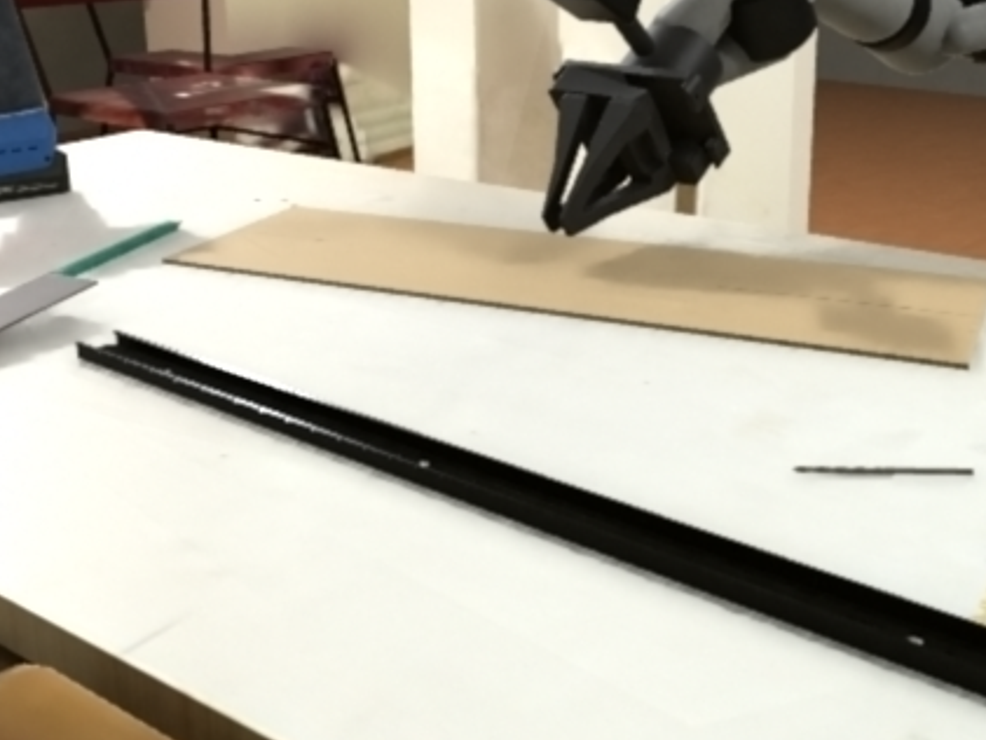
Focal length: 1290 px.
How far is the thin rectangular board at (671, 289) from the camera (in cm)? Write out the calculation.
Physical size ≈ 45.1 cm
Edges: (208, 238), (983, 324)
Apparent size = √((983 − 208)² + (324 − 238)²) = 780 px
Distance = focal length × physical size ÷ apparent size = 1290 × 45.1 ÷ 780 = 74.6 cm
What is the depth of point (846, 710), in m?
0.343
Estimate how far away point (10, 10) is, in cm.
90.9
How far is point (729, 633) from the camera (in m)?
0.379
